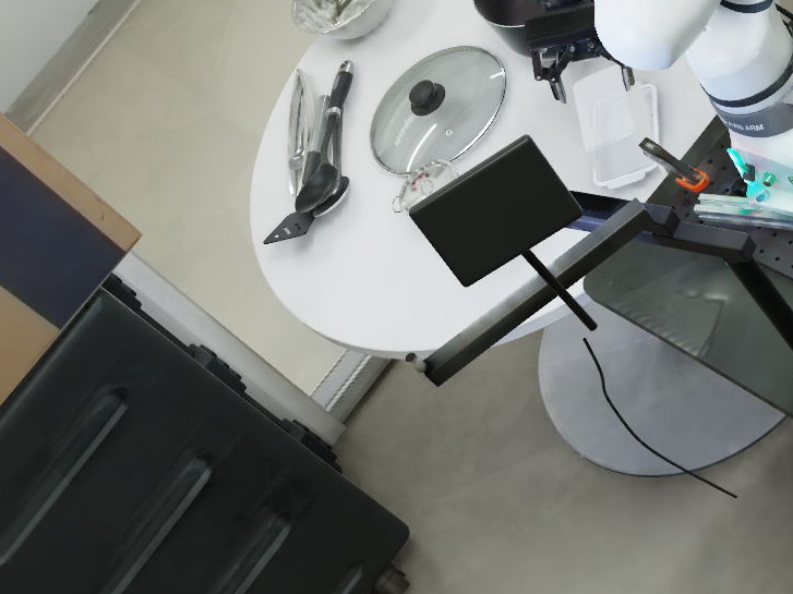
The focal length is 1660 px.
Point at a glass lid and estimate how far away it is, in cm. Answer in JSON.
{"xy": [440, 116], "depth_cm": 253.2}
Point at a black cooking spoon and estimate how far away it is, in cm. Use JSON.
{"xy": [337, 99], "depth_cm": 269.2}
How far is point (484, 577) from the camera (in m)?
2.98
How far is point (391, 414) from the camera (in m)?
3.32
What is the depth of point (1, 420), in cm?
244.0
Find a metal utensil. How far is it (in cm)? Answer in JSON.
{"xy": [300, 79], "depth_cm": 280.7}
